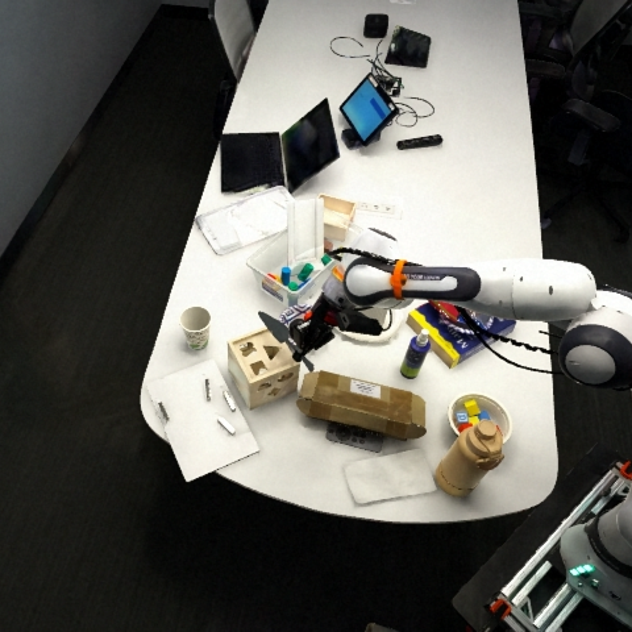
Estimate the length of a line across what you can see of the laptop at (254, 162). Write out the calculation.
Real size ≈ 23.2 cm
Opposite edges: (219, 164), (282, 161)
Size in pixels = √((282 - 219)² + (164 - 161)²) = 63 px
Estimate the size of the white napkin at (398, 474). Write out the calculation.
Real size ≈ 20.3 cm
Opposite edges: (349, 484), (429, 469)
Size in pixels = √((429 - 349)² + (484 - 469)²) = 81 px
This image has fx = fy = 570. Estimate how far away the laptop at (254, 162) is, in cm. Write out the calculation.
Depth = focal length × real size / size in pixels = 570 × 23.2 / 63 = 209.9 cm
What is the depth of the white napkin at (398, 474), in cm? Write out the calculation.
Depth = focal length × real size / size in pixels = 570 × 20.3 / 81 = 142.9 cm
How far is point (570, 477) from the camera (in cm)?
139.5
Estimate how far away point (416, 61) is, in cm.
250.7
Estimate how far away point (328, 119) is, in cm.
202.9
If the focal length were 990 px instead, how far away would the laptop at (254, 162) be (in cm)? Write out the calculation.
Depth = focal length × real size / size in pixels = 990 × 23.2 / 63 = 364.6 cm
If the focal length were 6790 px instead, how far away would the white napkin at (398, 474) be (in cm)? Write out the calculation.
Depth = focal length × real size / size in pixels = 6790 × 20.3 / 81 = 1701.7 cm
